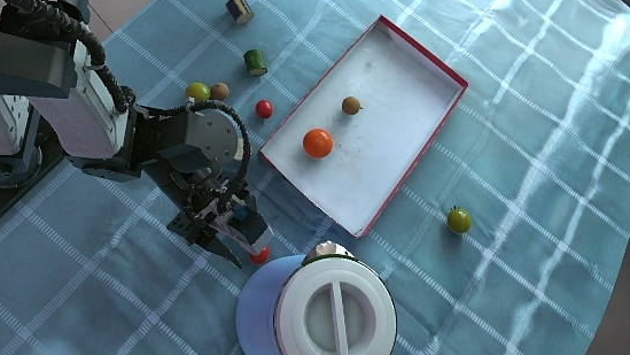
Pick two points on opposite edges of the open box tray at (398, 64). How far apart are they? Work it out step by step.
Actual size ≈ 19.3 cm
Opposite edges: (318, 81), (415, 164)
Size in the image = √((415 − 318)² + (164 − 81)²) = 128 px
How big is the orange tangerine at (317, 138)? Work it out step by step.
Actual size ≈ 4.2 cm
Opposite edges: (317, 128), (317, 158)
Size in the image = 158 − 128 = 30 px
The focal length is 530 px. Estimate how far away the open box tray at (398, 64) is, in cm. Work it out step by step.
Depth = focal length × actual size ÷ size in the image = 530 × 19.3 ÷ 128 = 79.9 cm
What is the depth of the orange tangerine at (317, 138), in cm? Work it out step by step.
Depth = focal length × actual size ÷ size in the image = 530 × 4.2 ÷ 30 = 74.2 cm
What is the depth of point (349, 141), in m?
0.793
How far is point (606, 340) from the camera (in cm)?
139.4
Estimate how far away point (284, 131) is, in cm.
77.8
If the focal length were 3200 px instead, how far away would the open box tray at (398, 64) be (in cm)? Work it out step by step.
Depth = focal length × actual size ÷ size in the image = 3200 × 19.3 ÷ 128 = 482.5 cm
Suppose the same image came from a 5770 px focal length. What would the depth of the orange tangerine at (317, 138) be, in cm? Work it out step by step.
Depth = focal length × actual size ÷ size in the image = 5770 × 4.2 ÷ 30 = 807.8 cm
